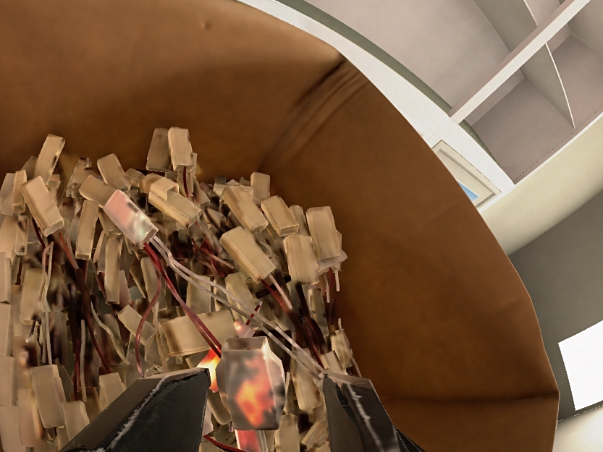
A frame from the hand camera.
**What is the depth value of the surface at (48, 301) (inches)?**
I'd say 3.7 in.

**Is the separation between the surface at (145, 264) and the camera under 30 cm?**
Yes

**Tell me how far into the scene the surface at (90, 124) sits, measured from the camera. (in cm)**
Depth: 14.7 cm.

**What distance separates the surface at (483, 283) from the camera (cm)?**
About 14.8 cm from the camera.

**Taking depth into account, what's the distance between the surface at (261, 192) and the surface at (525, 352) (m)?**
Best guess: 0.214 m.

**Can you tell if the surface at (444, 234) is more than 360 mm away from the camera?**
No

